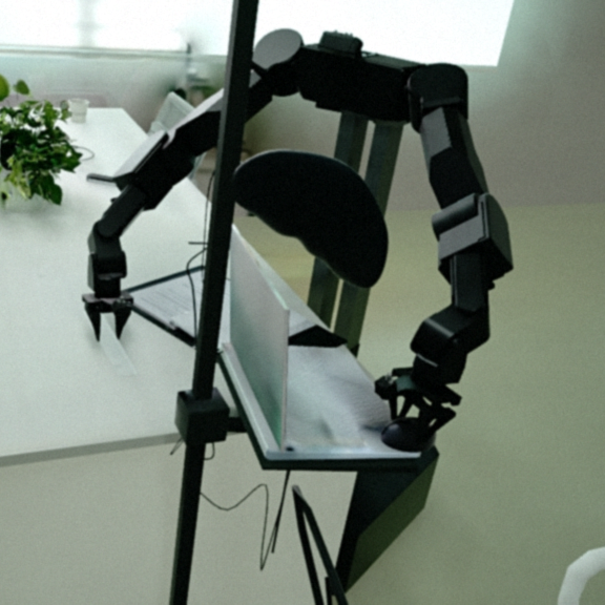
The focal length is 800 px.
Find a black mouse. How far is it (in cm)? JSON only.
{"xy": [395, 430], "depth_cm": 128.6}
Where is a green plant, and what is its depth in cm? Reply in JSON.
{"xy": [36, 155], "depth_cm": 222.6}
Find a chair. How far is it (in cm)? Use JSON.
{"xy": [582, 565], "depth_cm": 139.9}
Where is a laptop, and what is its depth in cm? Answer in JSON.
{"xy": [332, 381], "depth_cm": 145.6}
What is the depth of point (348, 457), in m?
1.256
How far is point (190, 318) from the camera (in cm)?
184.2
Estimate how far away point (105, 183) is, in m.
2.671
